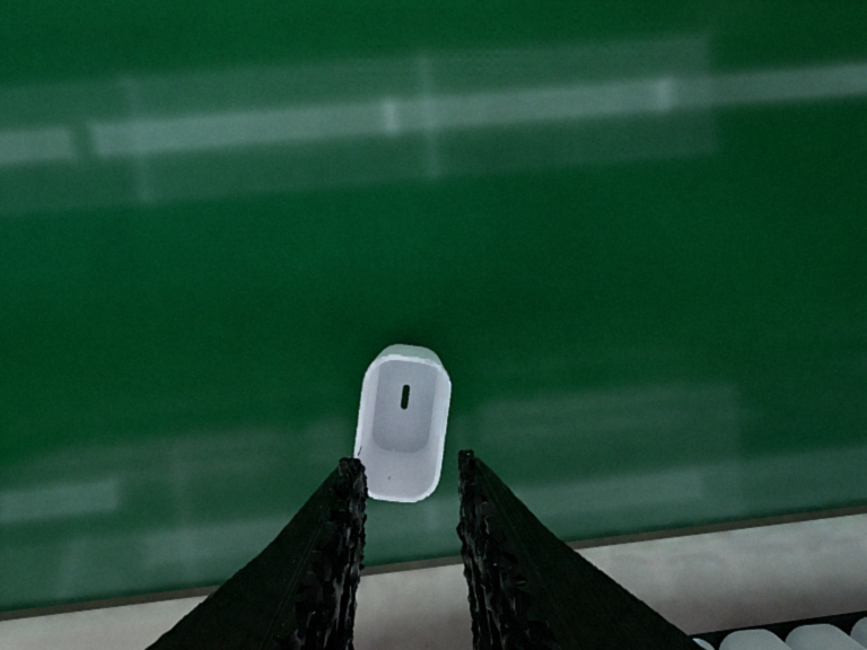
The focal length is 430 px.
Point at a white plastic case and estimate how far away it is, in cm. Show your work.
Position in the image: (411, 476)
Edge pixels: (392, 500), (412, 345)
Size in pixels = √((412 − 392)² + (500 − 345)²) = 156 px
Real size ≈ 5.0 cm
Distance from the camera = focal length × real size / size in pixels = 430 × 5.0 / 156 = 13.8 cm
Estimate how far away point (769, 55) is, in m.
0.175
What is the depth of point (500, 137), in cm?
17.1
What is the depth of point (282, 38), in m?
0.166
